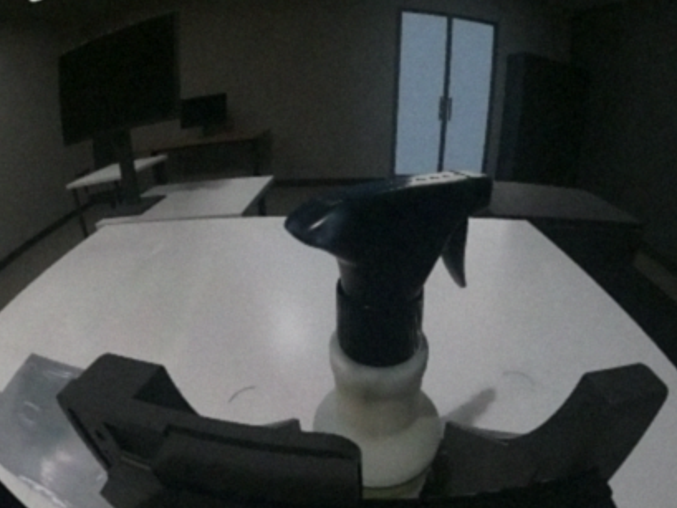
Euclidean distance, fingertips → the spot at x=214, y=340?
roughly 30.8 cm
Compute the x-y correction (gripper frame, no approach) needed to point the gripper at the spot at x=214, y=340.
You'd move 21.0 cm left and 9.3 cm down.
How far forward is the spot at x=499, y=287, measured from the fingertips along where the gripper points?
35.2 cm along the approach axis.
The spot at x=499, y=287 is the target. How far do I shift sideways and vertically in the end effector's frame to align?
Go 20.5 cm right and 8.7 cm down.
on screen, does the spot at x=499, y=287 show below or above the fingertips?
The spot at x=499, y=287 appears above the fingertips in the picture.
